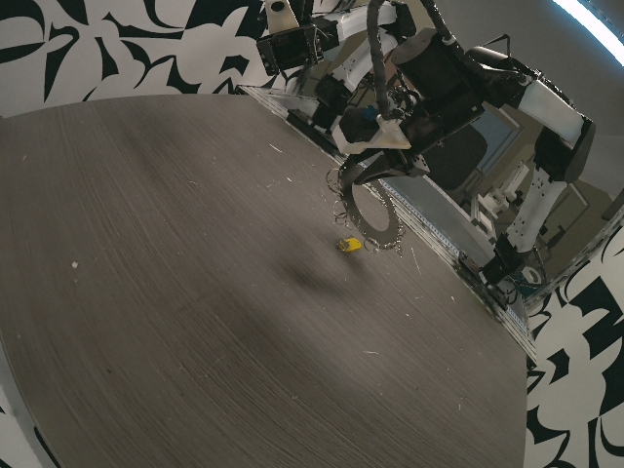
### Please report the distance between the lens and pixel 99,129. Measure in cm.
33.9

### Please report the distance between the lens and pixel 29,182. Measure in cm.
21.0

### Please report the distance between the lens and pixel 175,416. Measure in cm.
16.7

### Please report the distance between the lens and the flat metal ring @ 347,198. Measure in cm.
34.0

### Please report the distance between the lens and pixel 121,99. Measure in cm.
42.3

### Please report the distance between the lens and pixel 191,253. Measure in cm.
28.9

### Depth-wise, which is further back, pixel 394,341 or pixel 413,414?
pixel 394,341

